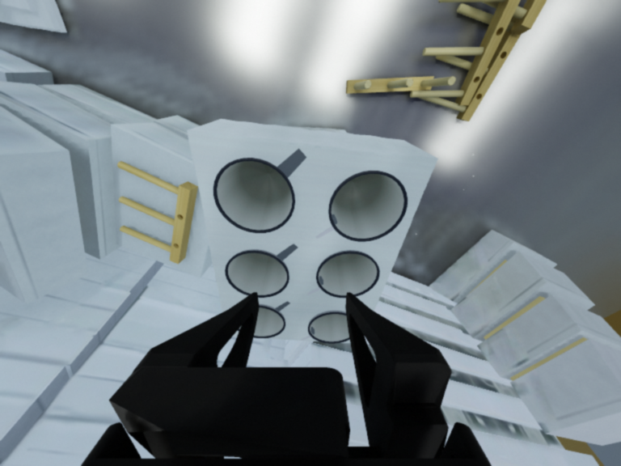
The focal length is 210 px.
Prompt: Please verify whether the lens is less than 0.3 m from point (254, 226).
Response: Yes

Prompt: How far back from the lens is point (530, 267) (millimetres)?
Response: Around 411 mm

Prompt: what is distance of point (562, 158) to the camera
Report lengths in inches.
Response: Around 16.3 in

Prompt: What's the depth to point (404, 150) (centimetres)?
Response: Around 13.9 cm

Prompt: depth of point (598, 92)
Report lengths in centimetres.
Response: Around 35.6 cm

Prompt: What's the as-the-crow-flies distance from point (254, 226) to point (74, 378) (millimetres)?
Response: Around 364 mm

